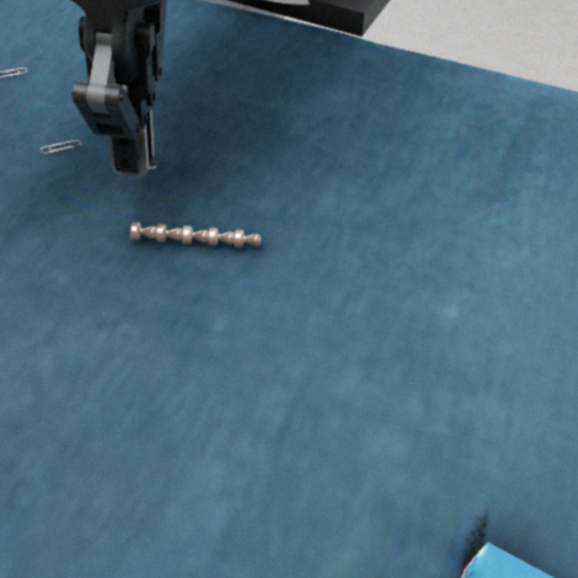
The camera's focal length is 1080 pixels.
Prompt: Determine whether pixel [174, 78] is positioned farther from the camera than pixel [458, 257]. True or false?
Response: True.

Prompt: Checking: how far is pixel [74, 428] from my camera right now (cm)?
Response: 56.7 cm.

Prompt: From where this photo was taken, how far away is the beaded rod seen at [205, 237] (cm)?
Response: 66.8 cm.

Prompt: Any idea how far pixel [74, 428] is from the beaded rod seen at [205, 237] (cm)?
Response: 15.7 cm.

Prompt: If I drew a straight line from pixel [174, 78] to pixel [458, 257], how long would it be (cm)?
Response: 26.9 cm.

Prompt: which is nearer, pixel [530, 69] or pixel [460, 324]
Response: Pixel [460, 324].

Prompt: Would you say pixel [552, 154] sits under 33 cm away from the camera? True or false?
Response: False.

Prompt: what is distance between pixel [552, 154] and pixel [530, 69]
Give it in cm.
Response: 154.3 cm.

